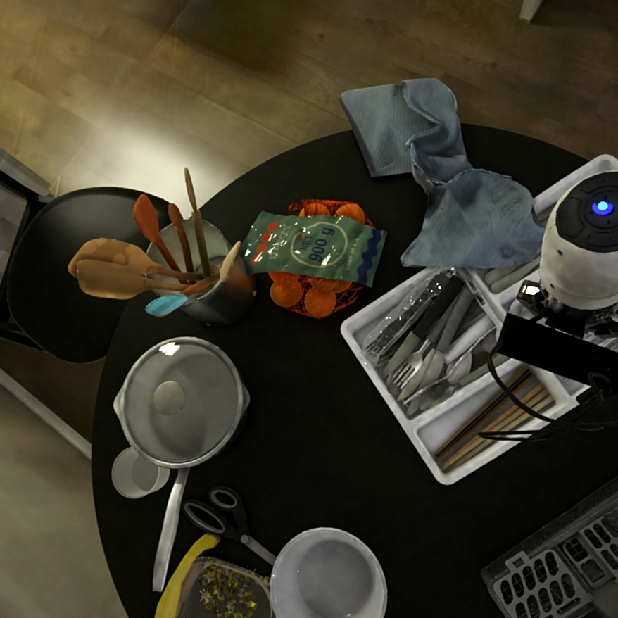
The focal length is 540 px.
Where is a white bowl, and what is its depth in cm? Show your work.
Pixel: (324, 565)
Edges: (270, 591), (387, 591)
Apparent size = 387 - 270 = 117 px
Real size ≈ 16.2 cm
Depth = focal length · real size / apparent size = 540 · 16.2 / 117 = 74.8 cm
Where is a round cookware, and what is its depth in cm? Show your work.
Pixel: (175, 387)
Edges: (135, 448), (227, 356)
Apparent size = √((227 - 135)² + (448 - 356)²) = 130 px
Real size ≈ 20.1 cm
Depth = focal length · real size / apparent size = 540 · 20.1 / 130 = 83.5 cm
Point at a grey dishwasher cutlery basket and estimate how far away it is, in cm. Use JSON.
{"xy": [612, 597], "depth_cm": 60.6}
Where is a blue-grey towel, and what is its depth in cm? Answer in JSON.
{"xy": [467, 220], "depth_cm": 84.3}
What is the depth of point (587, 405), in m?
0.811
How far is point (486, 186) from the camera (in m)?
0.876
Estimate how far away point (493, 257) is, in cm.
82.9
